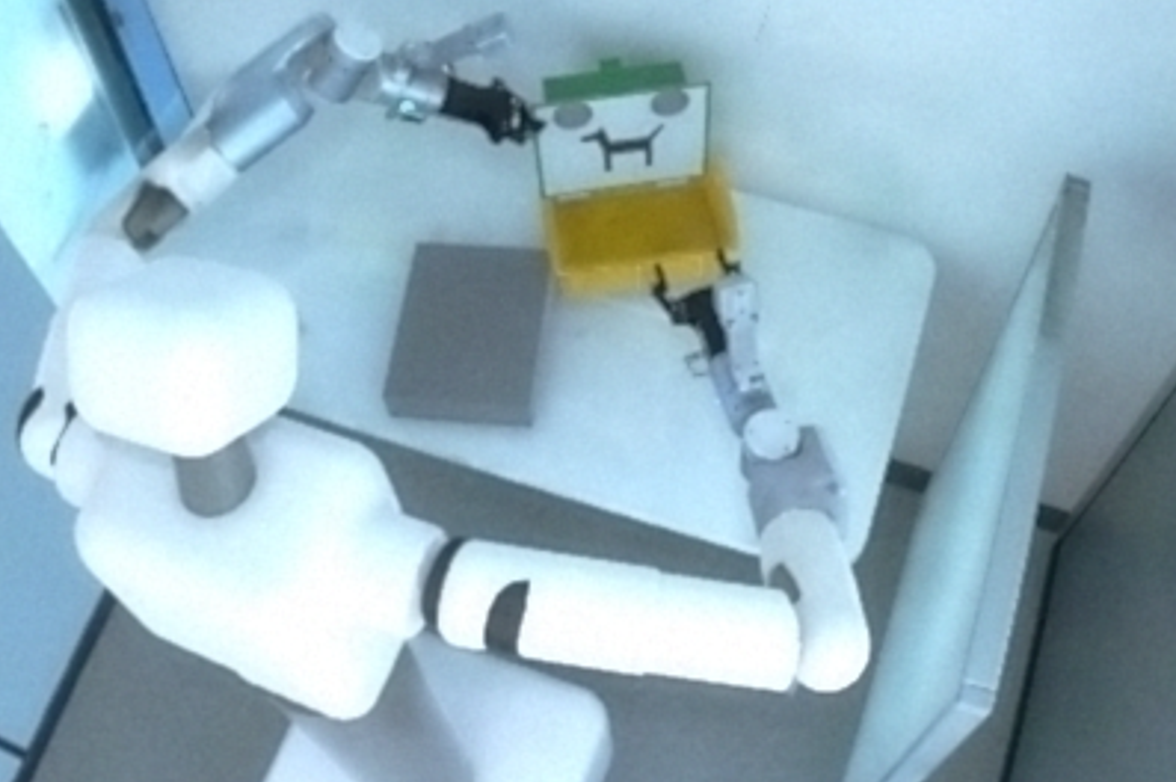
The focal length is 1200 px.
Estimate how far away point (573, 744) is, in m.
1.810
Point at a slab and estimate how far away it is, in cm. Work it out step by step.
Pixel: (454, 291)
Edges: (397, 322), (544, 344)
Size in pixels = √((544 − 397)² + (344 − 322)²) = 149 px
Real size ≈ 20.0 cm
Distance = focal length × real size ÷ size in pixels = 1200 × 20.0 ÷ 149 = 161.1 cm
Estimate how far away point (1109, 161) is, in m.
1.427
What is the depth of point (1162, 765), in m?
1.252
